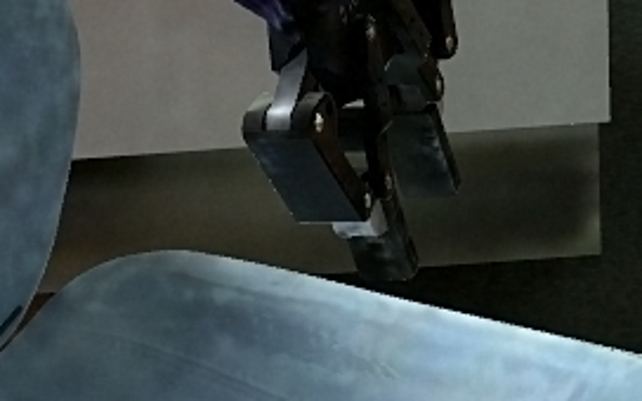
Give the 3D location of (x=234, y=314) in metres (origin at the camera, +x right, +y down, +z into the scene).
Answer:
(-0.036, 0.048, 2.509)

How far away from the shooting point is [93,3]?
340.4 cm

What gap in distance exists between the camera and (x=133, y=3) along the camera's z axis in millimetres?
3406

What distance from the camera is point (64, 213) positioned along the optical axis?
11.522 feet

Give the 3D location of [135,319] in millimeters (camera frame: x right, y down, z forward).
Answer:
(-79, 51, 2528)

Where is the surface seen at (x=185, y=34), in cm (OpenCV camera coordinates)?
(-7.8, -9.6, 342.1)

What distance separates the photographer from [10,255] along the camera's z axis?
253.6 centimetres

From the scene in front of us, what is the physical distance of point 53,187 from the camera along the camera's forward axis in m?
2.539

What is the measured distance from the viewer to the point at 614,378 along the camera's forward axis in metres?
2.422

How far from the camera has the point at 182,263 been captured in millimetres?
2540

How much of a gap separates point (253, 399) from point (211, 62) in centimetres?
96.5

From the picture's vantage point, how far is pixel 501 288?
3.532 metres

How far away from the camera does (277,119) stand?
81.02 inches
